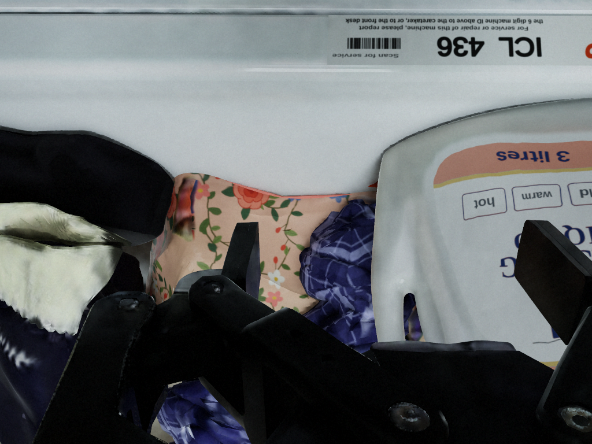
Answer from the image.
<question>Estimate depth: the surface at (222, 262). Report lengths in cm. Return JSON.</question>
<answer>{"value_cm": 41.0}</answer>
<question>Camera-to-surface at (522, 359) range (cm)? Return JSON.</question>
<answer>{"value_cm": 9.7}</answer>
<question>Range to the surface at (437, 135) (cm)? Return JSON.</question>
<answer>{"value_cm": 32.9}</answer>
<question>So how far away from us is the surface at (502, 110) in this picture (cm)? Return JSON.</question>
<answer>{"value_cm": 31.2}</answer>
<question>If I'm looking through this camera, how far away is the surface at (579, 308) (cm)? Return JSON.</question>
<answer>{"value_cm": 12.6}</answer>
